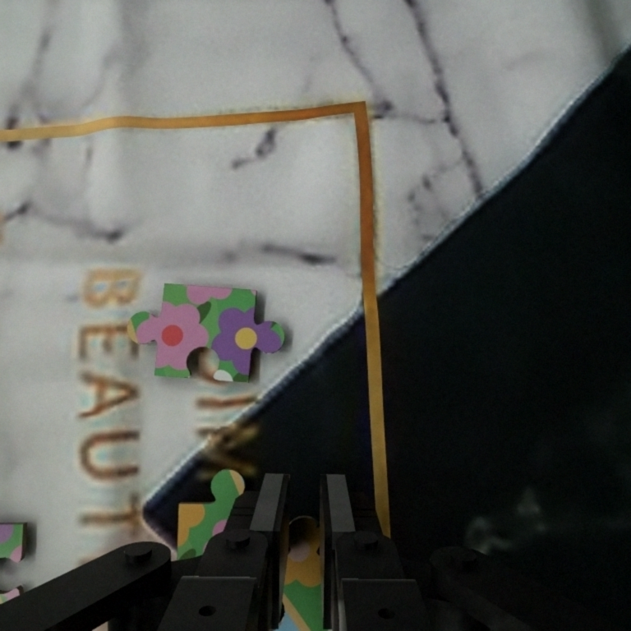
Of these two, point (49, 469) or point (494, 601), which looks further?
point (49, 469)

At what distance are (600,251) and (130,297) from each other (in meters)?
0.154

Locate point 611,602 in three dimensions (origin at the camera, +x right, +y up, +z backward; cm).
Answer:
(9.2, -8.9, -17.0)

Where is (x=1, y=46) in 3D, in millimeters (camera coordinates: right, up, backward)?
(-110, 95, -193)

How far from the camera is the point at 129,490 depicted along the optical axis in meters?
0.172

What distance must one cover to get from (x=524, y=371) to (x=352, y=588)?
112 mm

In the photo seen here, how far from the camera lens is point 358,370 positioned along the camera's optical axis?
0.178 meters

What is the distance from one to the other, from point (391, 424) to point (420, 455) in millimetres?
13

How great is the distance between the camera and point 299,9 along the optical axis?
0.195 m

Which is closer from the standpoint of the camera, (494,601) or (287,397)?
(494,601)

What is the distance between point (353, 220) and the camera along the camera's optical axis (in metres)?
0.182

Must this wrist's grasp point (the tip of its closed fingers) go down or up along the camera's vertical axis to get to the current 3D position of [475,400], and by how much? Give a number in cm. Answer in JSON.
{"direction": "up", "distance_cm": 2.8}

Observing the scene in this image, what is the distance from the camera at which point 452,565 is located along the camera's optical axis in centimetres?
10.3

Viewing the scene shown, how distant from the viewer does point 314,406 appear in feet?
0.582

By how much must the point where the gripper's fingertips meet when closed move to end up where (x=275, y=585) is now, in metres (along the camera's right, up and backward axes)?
(-0.006, -0.003, 0.030)

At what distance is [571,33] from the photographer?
0.598 feet

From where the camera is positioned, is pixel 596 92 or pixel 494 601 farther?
pixel 596 92

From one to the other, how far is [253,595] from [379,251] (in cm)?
12.1

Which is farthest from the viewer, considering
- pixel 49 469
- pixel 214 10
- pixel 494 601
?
pixel 214 10

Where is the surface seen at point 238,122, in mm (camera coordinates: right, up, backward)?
(-27, 67, -189)

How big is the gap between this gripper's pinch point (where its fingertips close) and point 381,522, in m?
0.036

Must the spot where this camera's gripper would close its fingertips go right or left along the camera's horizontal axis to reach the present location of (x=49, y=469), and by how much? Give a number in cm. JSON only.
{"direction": "left", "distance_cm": 8.2}

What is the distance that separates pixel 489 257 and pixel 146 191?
11.6cm

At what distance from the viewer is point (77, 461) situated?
0.569 ft

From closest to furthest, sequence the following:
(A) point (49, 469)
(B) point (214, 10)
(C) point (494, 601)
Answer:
(C) point (494, 601), (A) point (49, 469), (B) point (214, 10)

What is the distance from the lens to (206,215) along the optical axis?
0.183 metres

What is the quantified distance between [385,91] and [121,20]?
95mm
